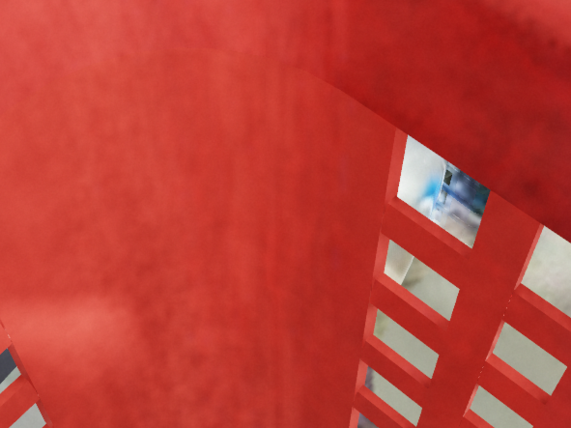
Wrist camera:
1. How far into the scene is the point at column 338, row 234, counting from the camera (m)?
0.061 m
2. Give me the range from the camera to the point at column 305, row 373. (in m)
0.079 m
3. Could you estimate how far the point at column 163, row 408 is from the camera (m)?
0.085 m
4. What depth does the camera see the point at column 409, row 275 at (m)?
0.892 m
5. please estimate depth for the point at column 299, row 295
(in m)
0.070 m
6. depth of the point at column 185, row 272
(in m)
0.071 m
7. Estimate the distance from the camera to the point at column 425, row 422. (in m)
0.069 m
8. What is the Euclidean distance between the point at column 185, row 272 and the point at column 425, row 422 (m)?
0.024 m
